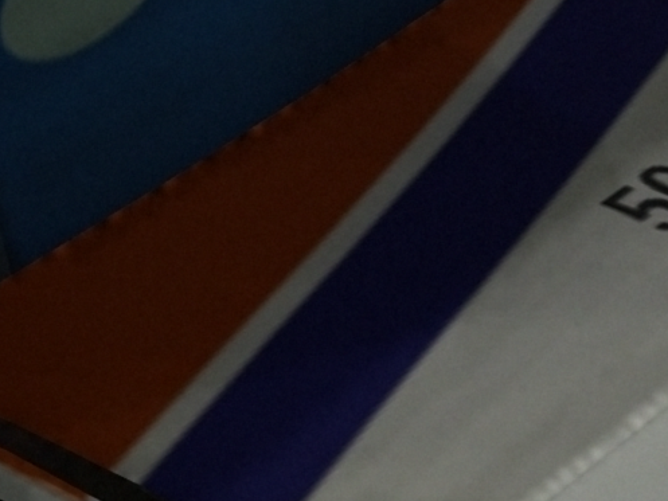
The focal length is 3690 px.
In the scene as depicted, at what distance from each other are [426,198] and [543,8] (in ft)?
0.093

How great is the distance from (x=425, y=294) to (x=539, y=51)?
0.112 ft

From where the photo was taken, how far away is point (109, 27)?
28.1 cm

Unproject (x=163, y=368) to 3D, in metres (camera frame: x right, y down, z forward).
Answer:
(-0.011, 0.008, 0.242)

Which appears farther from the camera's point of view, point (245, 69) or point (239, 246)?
point (245, 69)

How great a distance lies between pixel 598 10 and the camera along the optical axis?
28.0cm

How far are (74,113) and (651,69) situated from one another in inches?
1.75

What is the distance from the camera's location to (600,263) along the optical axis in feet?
0.818

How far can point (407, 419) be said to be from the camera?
23.5cm

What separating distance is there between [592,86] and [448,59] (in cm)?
1.2

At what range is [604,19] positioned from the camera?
0.278 meters

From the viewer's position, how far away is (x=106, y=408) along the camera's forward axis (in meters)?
0.238

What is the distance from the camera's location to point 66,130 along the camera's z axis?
282mm

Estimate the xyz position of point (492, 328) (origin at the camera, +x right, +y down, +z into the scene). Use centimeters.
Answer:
(1.0, 0.5, 24.3)

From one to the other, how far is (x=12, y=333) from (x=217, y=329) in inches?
0.54

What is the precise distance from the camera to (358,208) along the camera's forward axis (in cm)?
25.8

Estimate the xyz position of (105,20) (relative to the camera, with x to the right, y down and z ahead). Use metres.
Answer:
(-0.017, -0.017, 0.281)

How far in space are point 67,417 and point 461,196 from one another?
3.6 centimetres

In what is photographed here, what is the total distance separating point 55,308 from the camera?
0.818 ft
